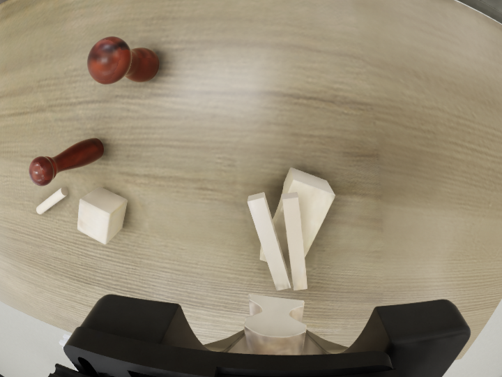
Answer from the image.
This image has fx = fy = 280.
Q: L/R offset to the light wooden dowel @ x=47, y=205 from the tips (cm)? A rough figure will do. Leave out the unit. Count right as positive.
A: -21
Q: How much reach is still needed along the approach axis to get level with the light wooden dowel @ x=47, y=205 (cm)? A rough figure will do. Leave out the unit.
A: 7
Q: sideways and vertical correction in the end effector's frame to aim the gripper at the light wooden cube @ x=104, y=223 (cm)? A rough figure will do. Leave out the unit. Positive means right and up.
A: -13, 5
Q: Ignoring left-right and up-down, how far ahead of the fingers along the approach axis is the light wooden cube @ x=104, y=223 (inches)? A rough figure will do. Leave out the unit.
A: 2
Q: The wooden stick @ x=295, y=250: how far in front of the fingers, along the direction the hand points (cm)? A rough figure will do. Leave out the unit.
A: 4
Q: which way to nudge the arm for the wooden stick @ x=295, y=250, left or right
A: right
